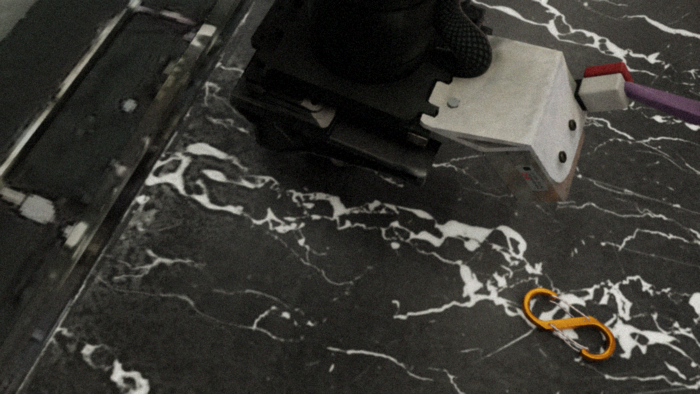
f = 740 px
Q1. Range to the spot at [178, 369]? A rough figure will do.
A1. Around 36 centimeters

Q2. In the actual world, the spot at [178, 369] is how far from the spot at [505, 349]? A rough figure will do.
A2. Around 16 centimeters

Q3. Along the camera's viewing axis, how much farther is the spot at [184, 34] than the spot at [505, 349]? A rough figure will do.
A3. Around 11 centimeters

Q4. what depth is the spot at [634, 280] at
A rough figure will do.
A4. Around 41 centimeters

